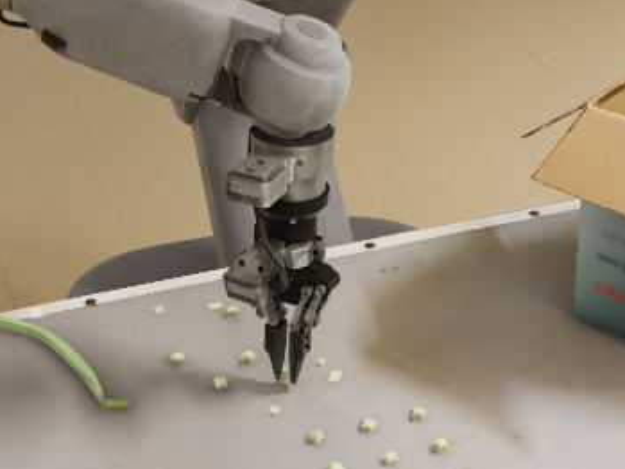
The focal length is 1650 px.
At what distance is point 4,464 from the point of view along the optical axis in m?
1.467

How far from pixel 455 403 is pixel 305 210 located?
0.798 ft

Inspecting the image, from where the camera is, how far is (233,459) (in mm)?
1471

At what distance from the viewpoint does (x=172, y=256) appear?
2.324 meters

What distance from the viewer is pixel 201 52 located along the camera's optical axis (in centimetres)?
139.0

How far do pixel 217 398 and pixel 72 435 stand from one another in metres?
0.142

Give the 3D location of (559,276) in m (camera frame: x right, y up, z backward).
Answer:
(0.256, -0.044, -1.728)

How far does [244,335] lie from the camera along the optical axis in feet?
5.381

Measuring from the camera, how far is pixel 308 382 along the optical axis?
1571mm

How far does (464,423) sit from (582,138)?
281 millimetres

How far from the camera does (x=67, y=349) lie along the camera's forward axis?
5.258ft

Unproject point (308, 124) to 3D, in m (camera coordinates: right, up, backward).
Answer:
(-0.003, 0.094, -1.405)

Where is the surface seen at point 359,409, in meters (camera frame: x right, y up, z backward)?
(0.043, -0.161, -1.533)

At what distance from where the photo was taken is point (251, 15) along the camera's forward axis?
139.3 cm

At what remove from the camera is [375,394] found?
155.2 cm
